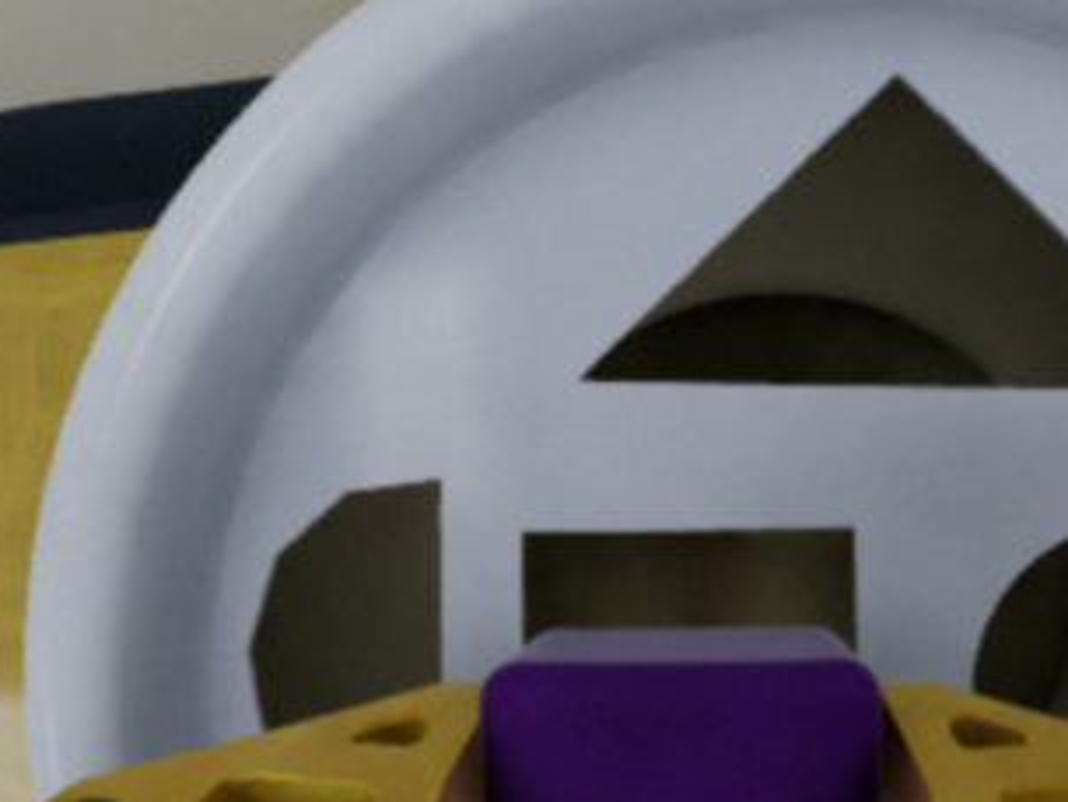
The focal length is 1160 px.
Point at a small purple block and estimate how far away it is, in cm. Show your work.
Location: (551, 726)
Opposite edges: (479, 735), (882, 735)
Apparent span = 882 - 479 = 403 px
Actual span ≈ 2.9 cm
Depth = focal length · actual span / apparent span = 1160 · 2.9 / 403 = 8.3 cm
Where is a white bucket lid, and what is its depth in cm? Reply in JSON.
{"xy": [716, 57], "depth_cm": 12.4}
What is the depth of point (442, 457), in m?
0.118
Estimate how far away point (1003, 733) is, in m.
0.079
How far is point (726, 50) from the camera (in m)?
0.124
